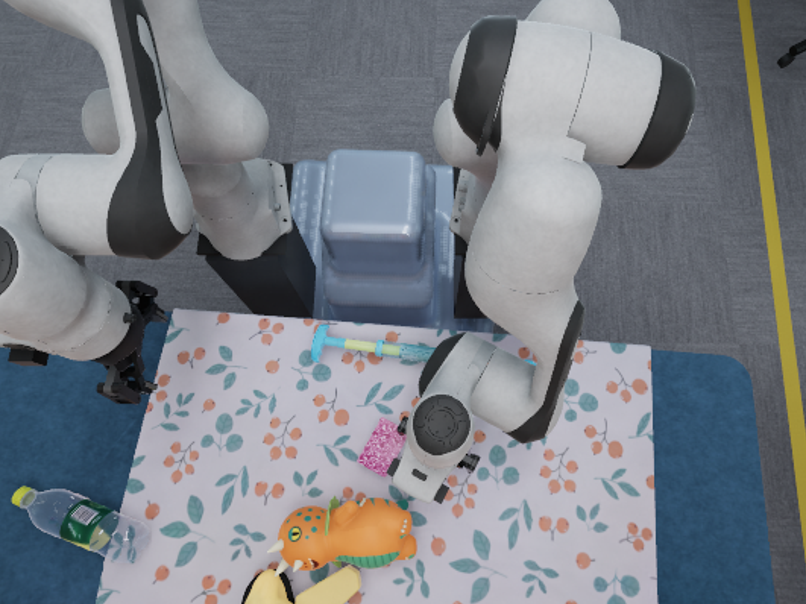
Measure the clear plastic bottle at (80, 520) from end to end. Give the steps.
Physical size ≈ 21.4 cm
Endpoints: (23, 496), (144, 548)
Apparent size = √((144 - 23)² + (548 - 496)²) = 132 px
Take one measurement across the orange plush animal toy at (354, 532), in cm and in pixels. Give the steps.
Physical size ≈ 20.5 cm
Endpoints: (277, 538), (411, 528)
Apparent size = √((411 - 277)² + (538 - 528)²) = 134 px
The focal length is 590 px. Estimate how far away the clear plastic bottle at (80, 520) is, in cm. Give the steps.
Distance from the camera = focal length · physical size / apparent size = 590 · 21.4 / 132 = 95.7 cm
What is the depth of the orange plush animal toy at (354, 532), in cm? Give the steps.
Distance from the camera = focal length · physical size / apparent size = 590 · 20.5 / 134 = 90.3 cm
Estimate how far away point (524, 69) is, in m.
0.485
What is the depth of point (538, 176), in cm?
49.2
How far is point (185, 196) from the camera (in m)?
0.567
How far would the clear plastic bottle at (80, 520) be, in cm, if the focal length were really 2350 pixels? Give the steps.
Distance from the camera = focal length · physical size / apparent size = 2350 · 21.4 / 132 = 381.0 cm
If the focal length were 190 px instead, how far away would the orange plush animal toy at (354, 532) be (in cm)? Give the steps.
Distance from the camera = focal length · physical size / apparent size = 190 · 20.5 / 134 = 29.1 cm
